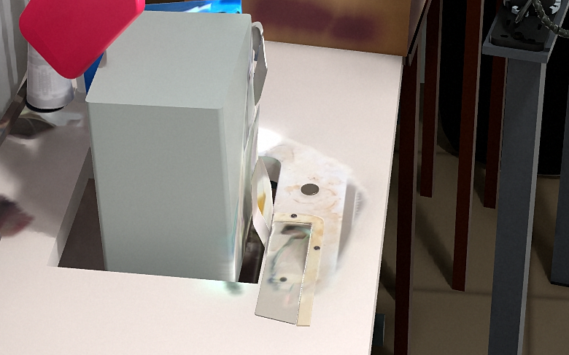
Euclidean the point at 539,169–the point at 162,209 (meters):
1.56
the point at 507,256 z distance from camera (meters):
2.50
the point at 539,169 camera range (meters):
3.55
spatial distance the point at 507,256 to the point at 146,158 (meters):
0.64
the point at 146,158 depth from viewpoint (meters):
2.11
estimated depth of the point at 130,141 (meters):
2.10
